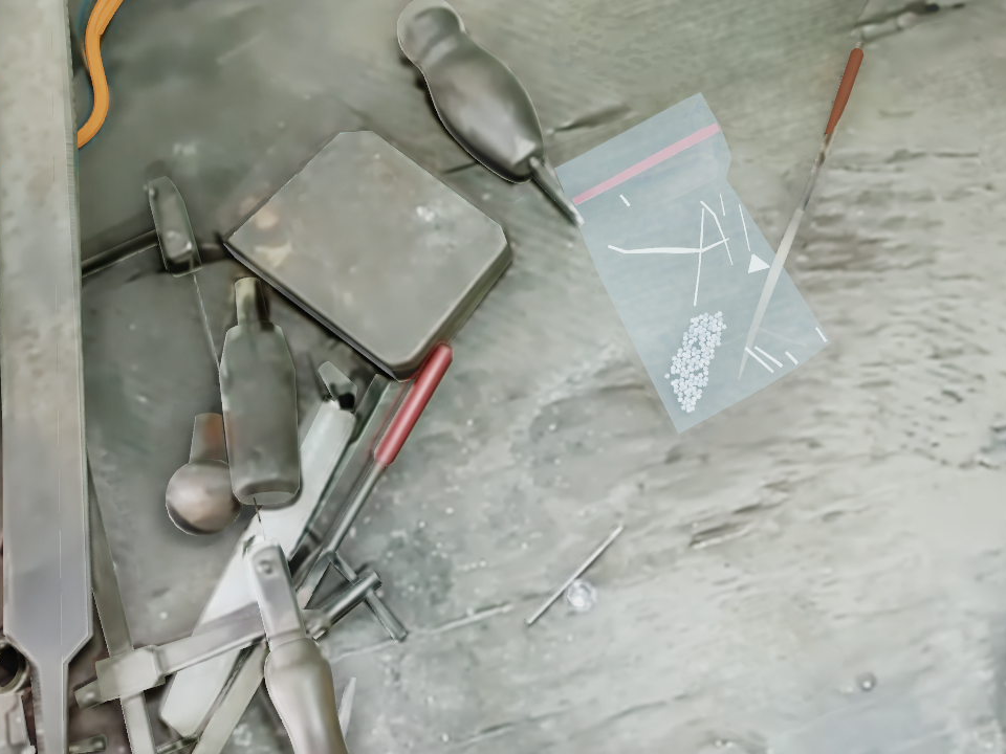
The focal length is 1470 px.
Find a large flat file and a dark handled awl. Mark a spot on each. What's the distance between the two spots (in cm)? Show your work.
Large flat file: pixel (28, 222), depth ≈ 50.0 cm
Dark handled awl: pixel (511, 152), depth ≈ 50.0 cm
Offset in the image plane ≈ 16.6 cm
Depth offset = 50.0 - 50.0 = 0.0 cm
Total distance = sqrt(offset in the image plane^2 + depth offset^2) = sqrt(16.6^2 + 0.0^2) = 16.6 cm
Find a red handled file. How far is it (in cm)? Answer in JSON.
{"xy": [394, 430], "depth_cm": 49.3}
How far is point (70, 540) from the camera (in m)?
0.478
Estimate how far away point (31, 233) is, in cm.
49.9
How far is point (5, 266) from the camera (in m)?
0.499
